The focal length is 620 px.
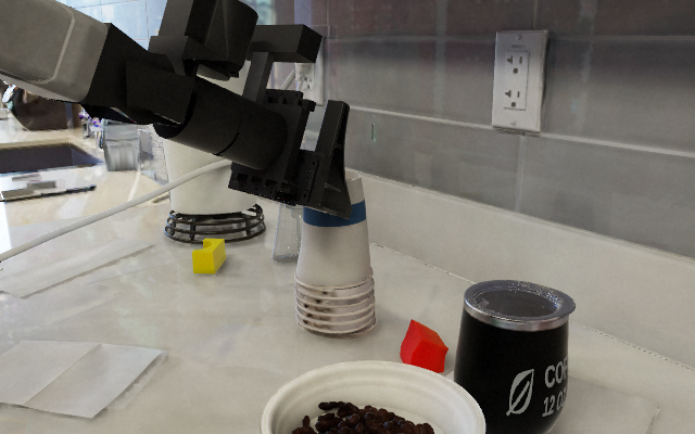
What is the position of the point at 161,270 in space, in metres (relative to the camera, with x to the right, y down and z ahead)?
(-0.261, 0.075, 0.873)

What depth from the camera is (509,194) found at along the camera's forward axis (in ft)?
2.54

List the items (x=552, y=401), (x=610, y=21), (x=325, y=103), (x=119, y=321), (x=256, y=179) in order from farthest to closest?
(x=325, y=103) → (x=119, y=321) → (x=610, y=21) → (x=256, y=179) → (x=552, y=401)

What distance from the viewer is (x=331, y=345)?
0.66 m

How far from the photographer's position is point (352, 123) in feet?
3.31

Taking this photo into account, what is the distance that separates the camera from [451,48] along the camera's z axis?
813 mm

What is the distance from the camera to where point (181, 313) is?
0.74 meters

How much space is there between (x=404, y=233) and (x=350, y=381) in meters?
0.46

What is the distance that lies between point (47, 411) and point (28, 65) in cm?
31.4

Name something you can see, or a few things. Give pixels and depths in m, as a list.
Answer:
- paper sheet (108,251): 0.942 m
- folded paper (91,387): 0.573 m
- tumbler lid (510,304): 0.488 m
- yellow block (211,257): 0.854 m

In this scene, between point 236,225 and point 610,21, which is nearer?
point 610,21

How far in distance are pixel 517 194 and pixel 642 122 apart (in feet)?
0.58

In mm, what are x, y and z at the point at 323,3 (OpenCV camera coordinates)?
(-40, -349, 1017)

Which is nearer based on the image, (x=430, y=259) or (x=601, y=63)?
(x=601, y=63)

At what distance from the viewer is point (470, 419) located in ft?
1.43

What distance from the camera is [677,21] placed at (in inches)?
23.01

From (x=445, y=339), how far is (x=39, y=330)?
0.45 m

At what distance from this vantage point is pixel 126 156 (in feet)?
5.02
